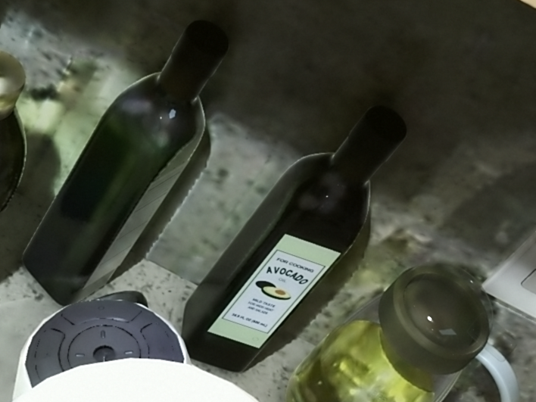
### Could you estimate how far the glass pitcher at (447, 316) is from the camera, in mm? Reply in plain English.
Close to 1045 mm.

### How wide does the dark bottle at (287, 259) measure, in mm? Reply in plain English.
Around 70 mm, I'd say.

